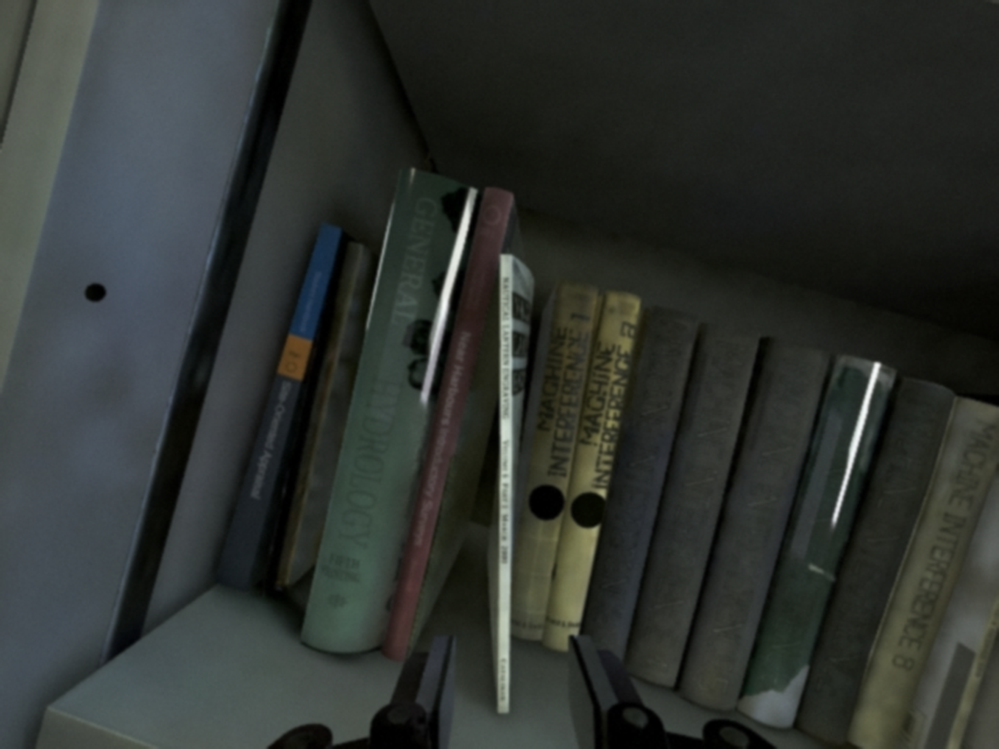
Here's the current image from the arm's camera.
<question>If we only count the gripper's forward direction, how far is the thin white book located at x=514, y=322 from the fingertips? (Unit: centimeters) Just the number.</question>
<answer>6.6</answer>
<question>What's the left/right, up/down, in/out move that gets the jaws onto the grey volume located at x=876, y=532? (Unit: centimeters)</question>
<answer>right: 24.8, up: 0.7, forward: 14.1</answer>
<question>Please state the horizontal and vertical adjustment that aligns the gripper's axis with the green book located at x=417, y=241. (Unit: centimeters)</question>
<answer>left: 4.7, up: 17.4</answer>
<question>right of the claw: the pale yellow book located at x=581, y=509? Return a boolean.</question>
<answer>true</answer>
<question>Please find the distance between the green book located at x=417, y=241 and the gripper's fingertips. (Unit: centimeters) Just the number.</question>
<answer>19.0</answer>
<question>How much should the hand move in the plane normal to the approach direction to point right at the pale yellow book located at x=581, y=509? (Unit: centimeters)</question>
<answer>right: 5.3, up: 2.1</answer>
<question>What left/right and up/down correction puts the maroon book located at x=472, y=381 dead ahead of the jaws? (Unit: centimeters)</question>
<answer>left: 2.0, up: 10.4</answer>
